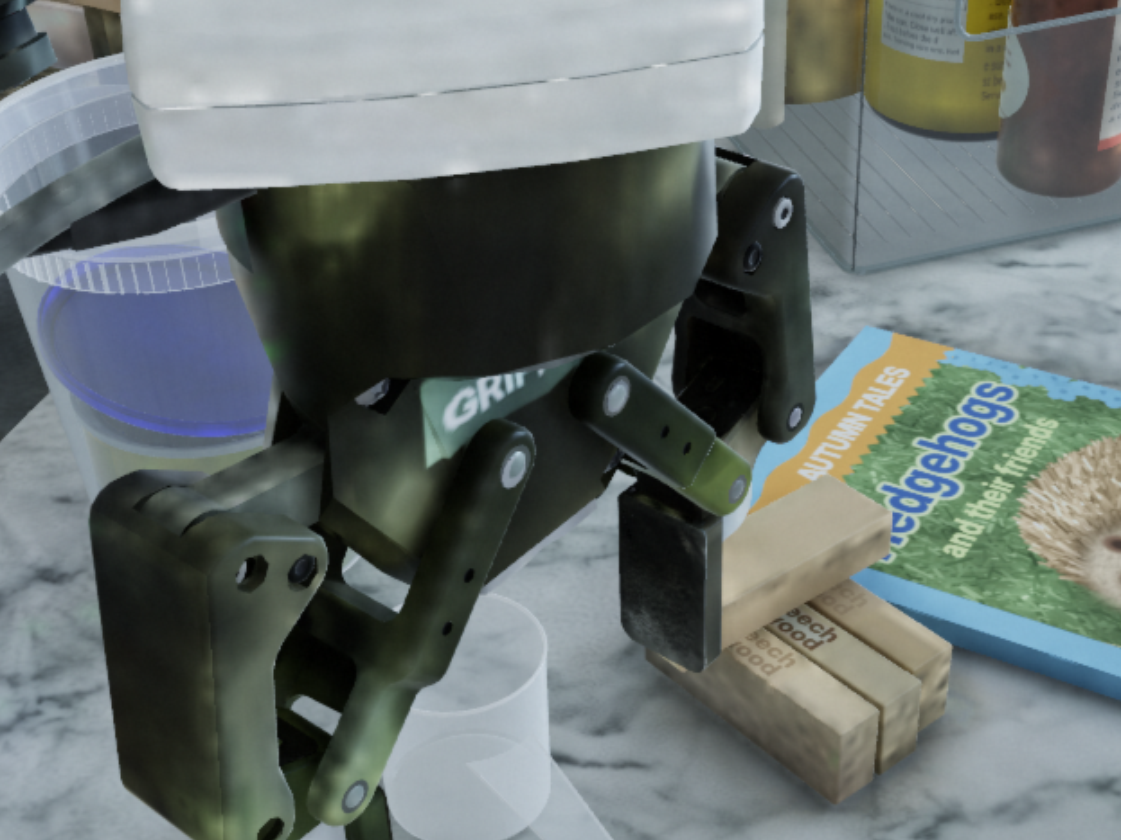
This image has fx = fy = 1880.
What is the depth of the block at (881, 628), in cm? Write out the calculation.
Real size ≈ 4.2 cm
Opposite edges: (841, 583), (946, 701)
Apparent size = √((946 - 841)² + (701 - 583)²) = 158 px
Distance from the camera = focal length × real size / apparent size = 1880 × 4.2 / 158 = 50.0 cm
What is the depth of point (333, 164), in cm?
18.7
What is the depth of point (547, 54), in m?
0.180
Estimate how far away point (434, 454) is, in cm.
28.7
